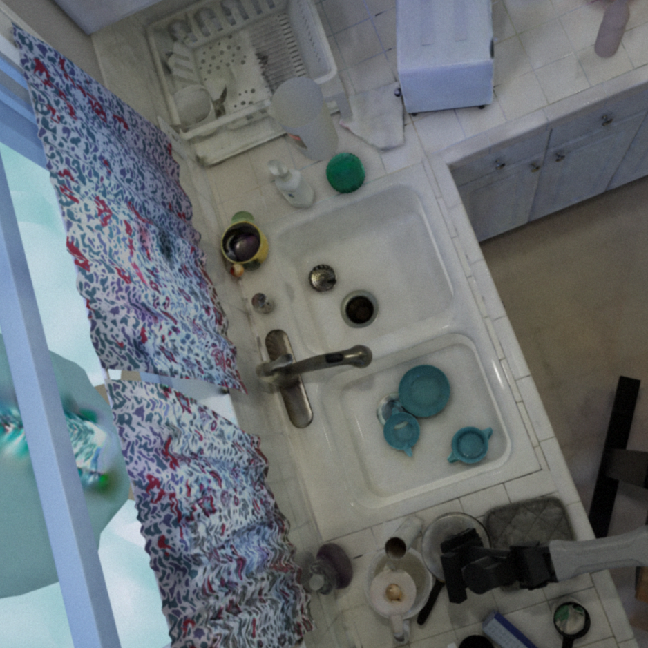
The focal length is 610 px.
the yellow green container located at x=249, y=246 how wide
about 0.12 m

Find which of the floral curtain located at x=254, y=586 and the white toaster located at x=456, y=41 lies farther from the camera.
the white toaster

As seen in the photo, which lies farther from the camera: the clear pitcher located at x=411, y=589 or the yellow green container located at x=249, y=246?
the yellow green container

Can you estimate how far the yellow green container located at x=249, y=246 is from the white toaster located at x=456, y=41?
about 0.70 m

